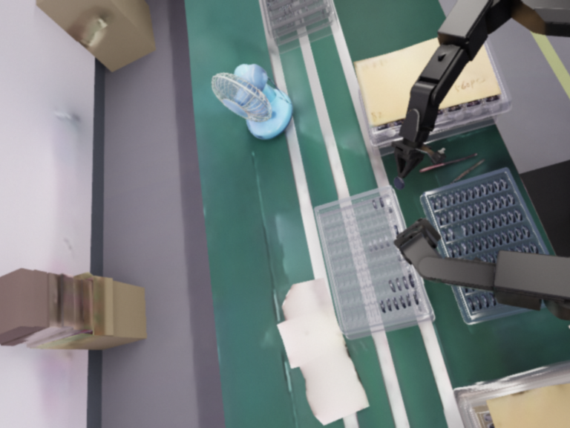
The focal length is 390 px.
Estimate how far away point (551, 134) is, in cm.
198.1
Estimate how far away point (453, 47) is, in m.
0.996
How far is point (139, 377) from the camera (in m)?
2.250
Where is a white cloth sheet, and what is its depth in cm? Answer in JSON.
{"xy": [317, 357], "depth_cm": 125.7}
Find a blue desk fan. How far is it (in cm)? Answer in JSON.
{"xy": [260, 115], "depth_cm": 143.9}
